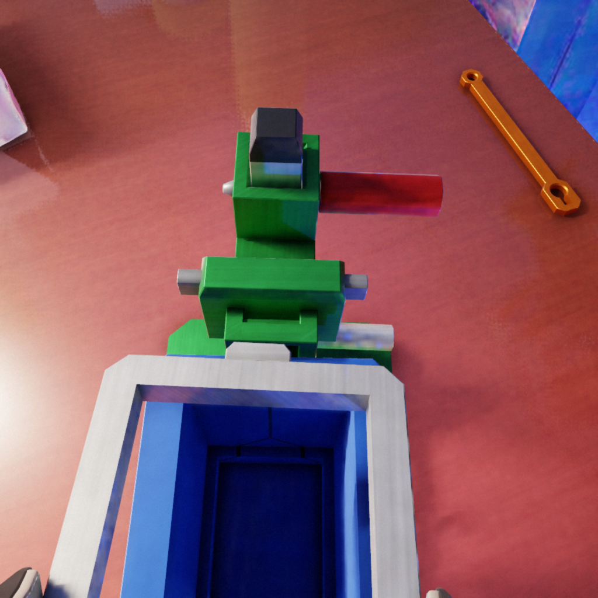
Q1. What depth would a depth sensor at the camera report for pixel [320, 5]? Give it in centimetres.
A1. 45.2

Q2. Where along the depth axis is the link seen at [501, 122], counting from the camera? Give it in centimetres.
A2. 39.0

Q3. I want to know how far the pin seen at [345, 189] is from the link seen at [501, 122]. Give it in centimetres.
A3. 25.7

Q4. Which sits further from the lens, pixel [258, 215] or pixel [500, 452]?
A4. pixel [500, 452]

